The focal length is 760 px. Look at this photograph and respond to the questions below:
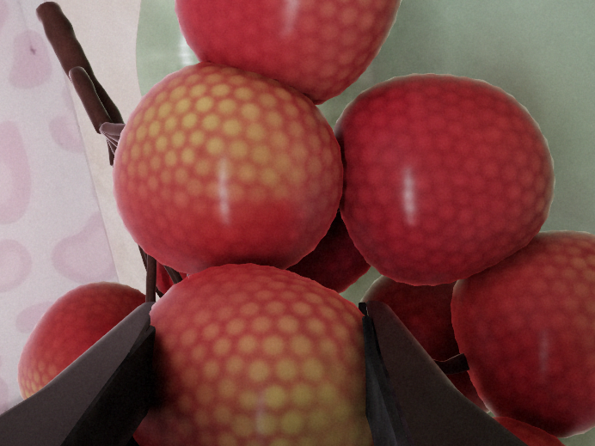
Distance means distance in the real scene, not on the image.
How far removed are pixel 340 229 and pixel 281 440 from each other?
0.063 m

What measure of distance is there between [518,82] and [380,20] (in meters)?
0.109

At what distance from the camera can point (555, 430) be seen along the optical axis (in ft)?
0.436

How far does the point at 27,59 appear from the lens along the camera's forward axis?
505mm

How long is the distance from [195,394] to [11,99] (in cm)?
46.0

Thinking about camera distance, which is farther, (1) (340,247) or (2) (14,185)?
(2) (14,185)

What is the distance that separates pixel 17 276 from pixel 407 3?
0.411 meters

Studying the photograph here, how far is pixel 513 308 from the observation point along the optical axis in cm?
13.0

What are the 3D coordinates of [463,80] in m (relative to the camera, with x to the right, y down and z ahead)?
(0.029, -0.025, 0.132)

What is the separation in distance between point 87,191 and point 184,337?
489mm

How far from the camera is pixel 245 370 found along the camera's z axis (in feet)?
0.311

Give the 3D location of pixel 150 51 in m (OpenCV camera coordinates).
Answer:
(-0.049, -0.057, 0.254)

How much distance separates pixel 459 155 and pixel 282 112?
0.098ft

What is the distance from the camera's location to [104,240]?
0.591 metres

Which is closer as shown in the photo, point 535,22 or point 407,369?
point 407,369

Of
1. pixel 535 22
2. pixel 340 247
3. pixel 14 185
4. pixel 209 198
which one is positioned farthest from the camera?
pixel 14 185

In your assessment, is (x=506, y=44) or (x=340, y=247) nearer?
(x=340, y=247)

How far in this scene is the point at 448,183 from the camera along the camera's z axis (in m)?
0.123

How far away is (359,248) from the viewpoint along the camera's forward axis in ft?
0.446

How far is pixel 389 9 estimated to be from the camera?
121 mm

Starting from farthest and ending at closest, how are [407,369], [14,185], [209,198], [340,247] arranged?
[14,185]
[340,247]
[209,198]
[407,369]

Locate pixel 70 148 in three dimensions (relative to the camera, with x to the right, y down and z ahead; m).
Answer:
(-0.162, -0.053, 0.547)

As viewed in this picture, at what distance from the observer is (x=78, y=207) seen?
56.7cm
